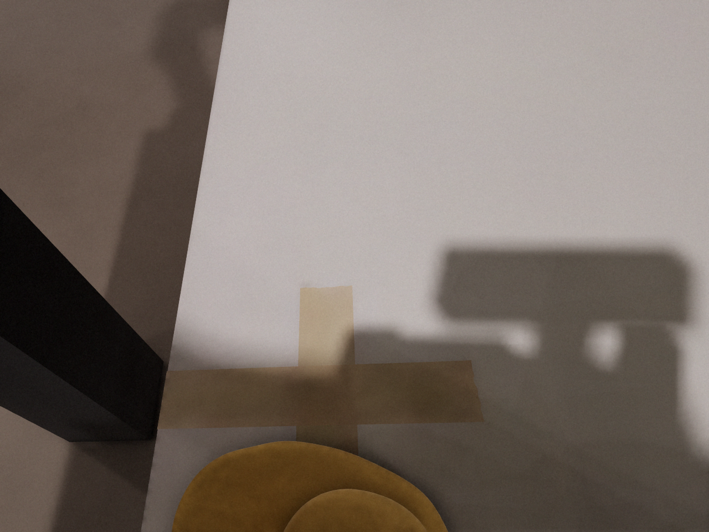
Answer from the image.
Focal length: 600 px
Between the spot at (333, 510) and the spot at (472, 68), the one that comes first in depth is the spot at (333, 510).
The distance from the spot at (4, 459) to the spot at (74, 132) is 74 centimetres.
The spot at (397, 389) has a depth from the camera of 24 centimetres.
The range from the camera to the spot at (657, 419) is 22 centimetres.
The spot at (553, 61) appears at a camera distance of 32 centimetres.
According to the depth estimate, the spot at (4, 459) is 101 centimetres from the camera.
